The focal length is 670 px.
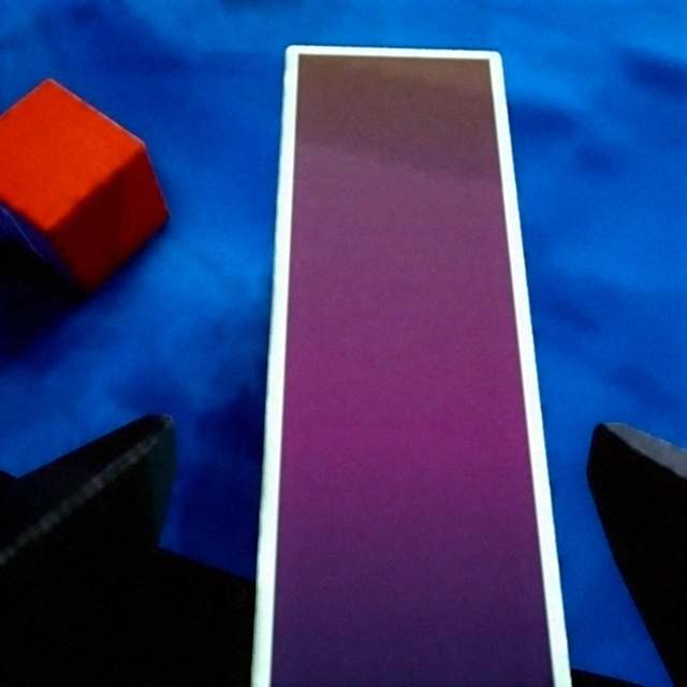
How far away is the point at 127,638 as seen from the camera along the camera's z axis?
0.139 m

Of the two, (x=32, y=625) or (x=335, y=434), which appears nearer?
(x=32, y=625)

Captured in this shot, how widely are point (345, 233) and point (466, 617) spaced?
0.056 metres

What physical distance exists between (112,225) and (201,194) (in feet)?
0.102

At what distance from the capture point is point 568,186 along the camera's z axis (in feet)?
0.606

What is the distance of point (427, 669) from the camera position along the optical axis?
79 mm

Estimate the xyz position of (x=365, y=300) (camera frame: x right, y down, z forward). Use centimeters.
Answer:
(0.3, -0.6, 9.8)

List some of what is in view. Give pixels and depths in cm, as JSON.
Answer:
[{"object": "rectangular box", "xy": [427, 213], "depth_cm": 10.4}, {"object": "red cube", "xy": [53, 142], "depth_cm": 14.8}]

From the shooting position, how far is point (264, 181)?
7.17 inches

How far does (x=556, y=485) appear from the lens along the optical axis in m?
0.152

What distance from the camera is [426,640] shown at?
8.0 centimetres

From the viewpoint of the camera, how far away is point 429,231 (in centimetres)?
10.2

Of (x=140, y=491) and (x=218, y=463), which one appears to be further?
(x=218, y=463)

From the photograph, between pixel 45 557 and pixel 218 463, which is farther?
pixel 218 463

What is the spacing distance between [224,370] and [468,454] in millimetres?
84

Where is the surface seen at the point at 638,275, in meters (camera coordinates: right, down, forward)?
(0.076, -0.018, 0.174)

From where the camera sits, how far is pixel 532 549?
0.277 ft
